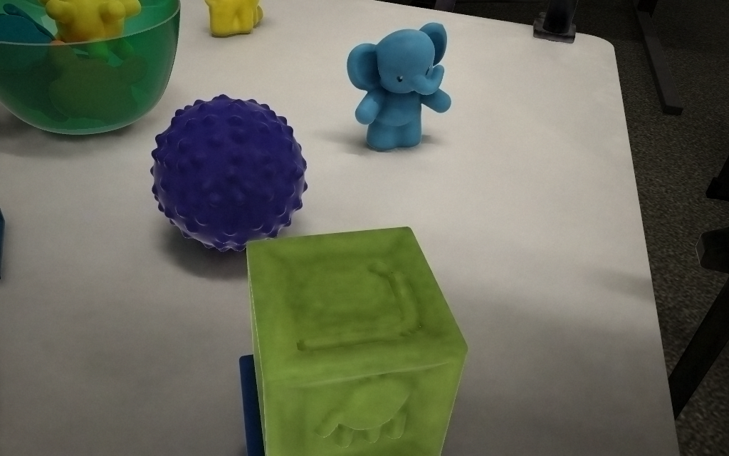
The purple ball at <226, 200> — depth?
29.2 cm
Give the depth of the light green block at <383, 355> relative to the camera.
15.0 cm
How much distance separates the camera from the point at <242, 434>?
24.9 cm
